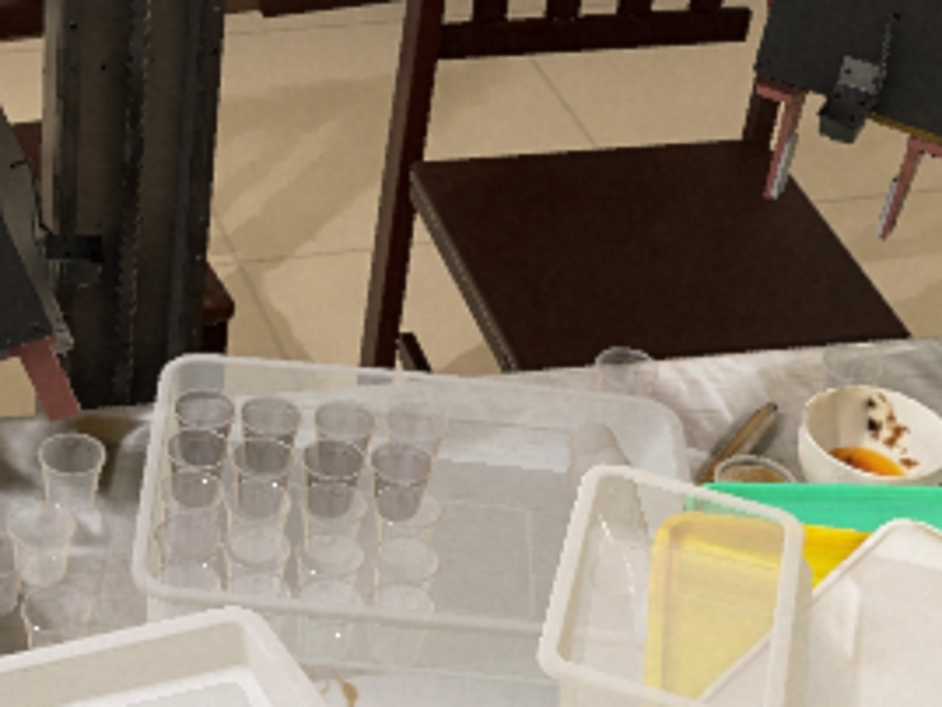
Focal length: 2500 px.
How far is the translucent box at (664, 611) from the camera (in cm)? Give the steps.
Real size: about 15.3 cm
Endpoints: (553, 586), (808, 644)
Size in pixels = sqrt((808 - 553)^2 + (644 - 586)^2) = 262 px
Depth = focal length * real size / size in pixels = 2500 * 15.3 / 262 = 146.0 cm
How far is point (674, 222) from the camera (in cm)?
266.5
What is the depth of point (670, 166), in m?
2.756
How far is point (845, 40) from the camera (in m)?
1.577
